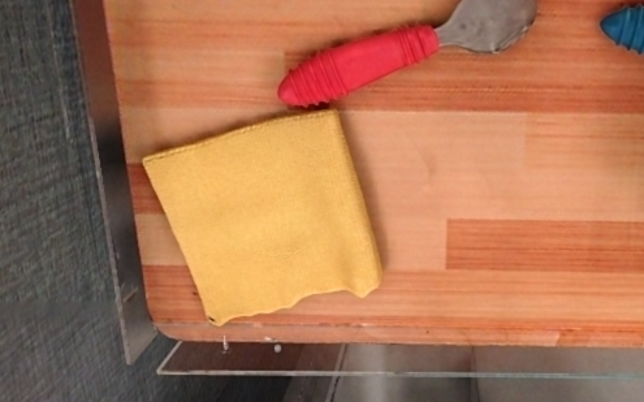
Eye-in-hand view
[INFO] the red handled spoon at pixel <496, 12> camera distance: 26.9 cm
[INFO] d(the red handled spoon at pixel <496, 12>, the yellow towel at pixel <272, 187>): 14.6 cm
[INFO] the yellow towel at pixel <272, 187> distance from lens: 32.3 cm
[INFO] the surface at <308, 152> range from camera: 30.8 cm
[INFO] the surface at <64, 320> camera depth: 34.5 cm
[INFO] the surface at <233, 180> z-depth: 32.4 cm
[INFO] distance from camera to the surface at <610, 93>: 28.2 cm
